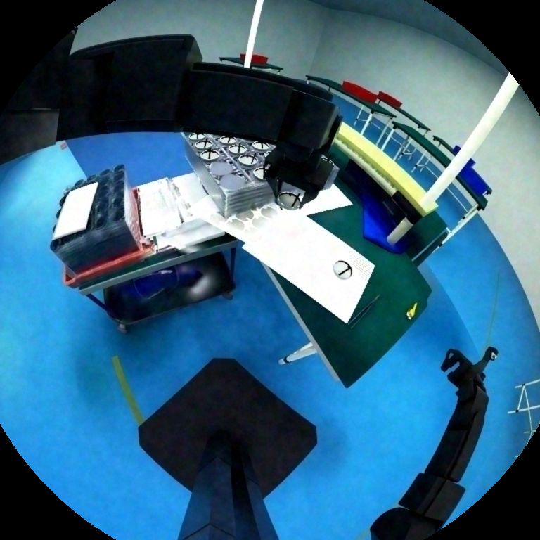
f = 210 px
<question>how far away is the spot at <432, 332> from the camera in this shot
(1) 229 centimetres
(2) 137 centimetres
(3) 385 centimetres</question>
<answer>2</answer>
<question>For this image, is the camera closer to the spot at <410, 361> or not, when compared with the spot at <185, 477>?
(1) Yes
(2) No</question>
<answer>2</answer>
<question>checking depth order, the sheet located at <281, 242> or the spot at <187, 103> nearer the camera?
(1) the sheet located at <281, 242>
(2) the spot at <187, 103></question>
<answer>2</answer>
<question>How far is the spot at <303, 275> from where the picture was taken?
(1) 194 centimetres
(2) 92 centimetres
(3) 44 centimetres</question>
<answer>3</answer>
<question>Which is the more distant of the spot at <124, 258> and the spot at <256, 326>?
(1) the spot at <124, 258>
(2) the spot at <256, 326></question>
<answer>2</answer>
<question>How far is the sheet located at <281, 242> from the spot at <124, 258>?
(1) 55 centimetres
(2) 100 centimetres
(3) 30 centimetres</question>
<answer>1</answer>
